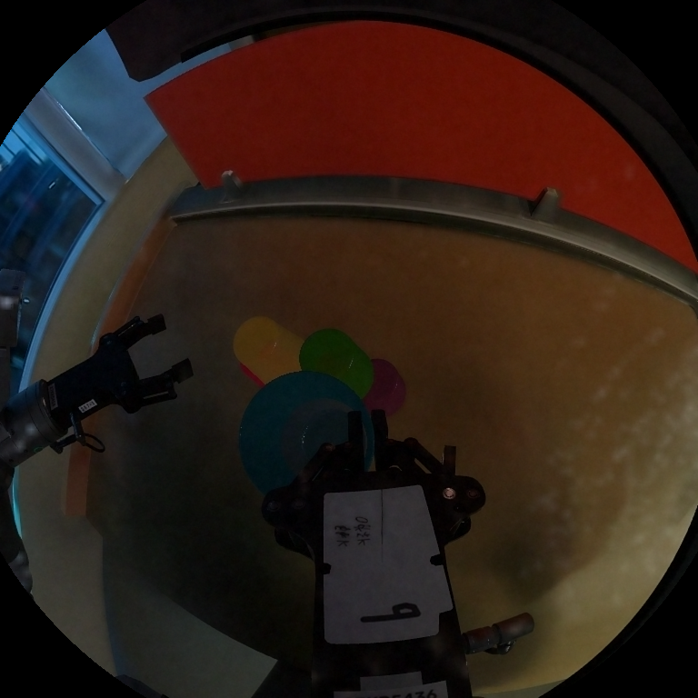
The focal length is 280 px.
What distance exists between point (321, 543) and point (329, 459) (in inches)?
2.01

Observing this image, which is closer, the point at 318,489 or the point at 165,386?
the point at 318,489

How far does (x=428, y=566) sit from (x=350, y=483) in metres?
0.047

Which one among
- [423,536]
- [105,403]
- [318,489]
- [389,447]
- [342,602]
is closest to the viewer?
[342,602]

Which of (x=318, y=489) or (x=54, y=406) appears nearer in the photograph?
(x=318, y=489)

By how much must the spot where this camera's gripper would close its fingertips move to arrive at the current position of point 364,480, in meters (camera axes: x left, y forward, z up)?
(0.004, -0.053, -0.012)

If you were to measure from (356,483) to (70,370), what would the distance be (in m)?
0.274

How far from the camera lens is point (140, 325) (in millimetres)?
234

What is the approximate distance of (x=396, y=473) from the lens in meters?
0.110

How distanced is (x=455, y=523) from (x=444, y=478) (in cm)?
2.2

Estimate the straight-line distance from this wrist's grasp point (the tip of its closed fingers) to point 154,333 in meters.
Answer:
0.247

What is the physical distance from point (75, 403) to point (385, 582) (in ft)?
0.859

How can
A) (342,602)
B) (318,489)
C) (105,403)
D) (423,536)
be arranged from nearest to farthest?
(342,602) < (423,536) < (318,489) < (105,403)

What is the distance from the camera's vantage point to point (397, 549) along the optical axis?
0.077m

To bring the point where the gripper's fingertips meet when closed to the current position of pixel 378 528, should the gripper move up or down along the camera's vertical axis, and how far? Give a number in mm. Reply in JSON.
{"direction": "down", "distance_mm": 22}

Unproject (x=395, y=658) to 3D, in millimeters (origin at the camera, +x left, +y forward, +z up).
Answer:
(-13, 41, -86)

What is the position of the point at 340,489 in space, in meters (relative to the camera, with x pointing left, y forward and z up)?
(0.004, 0.103, -0.057)

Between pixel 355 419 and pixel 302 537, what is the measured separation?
0.075 meters

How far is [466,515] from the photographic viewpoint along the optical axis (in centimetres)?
8.6

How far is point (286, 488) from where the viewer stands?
10.3cm

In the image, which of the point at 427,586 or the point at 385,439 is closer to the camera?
the point at 427,586

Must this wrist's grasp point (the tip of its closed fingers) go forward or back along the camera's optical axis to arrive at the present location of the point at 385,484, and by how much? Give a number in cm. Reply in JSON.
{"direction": "back", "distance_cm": 5.6}

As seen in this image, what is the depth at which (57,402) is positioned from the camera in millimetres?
143

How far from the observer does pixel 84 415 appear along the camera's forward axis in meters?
0.166

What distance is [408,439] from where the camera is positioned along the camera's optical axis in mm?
132

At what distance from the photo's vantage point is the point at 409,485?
0.102 metres

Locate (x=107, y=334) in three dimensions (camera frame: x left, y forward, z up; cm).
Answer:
(24.5, 20.7, 1.4)
